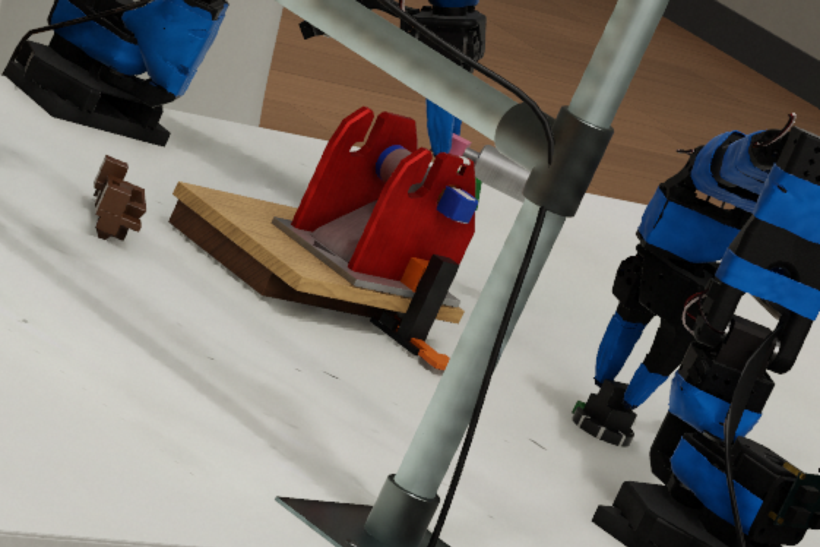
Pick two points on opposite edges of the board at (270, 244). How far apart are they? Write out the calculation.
Physical size ≈ 14.2 cm
Opposite edges: (193, 184), (361, 315)
Size in pixels = √((361 − 193)² + (315 − 184)²) = 213 px
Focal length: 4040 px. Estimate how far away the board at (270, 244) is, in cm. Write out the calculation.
Distance from the camera = focal length × physical size ÷ size in pixels = 4040 × 14.2 ÷ 213 = 269.3 cm
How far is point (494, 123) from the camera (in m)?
2.18
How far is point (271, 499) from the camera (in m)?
2.20
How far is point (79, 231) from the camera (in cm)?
255.9
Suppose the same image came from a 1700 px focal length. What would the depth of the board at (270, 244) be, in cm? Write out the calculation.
Distance from the camera = focal length × physical size ÷ size in pixels = 1700 × 14.2 ÷ 213 = 113.3 cm
